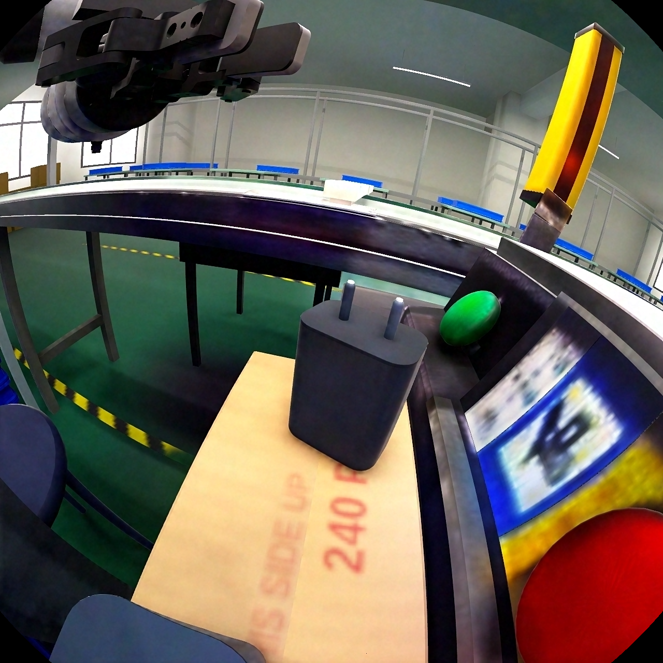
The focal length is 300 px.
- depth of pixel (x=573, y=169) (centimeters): 13
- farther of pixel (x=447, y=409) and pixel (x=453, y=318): pixel (x=453, y=318)
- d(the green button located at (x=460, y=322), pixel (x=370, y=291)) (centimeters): 14
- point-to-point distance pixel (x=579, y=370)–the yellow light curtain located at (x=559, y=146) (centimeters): 16
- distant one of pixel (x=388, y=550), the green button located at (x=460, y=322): green button located at (x=460, y=322)
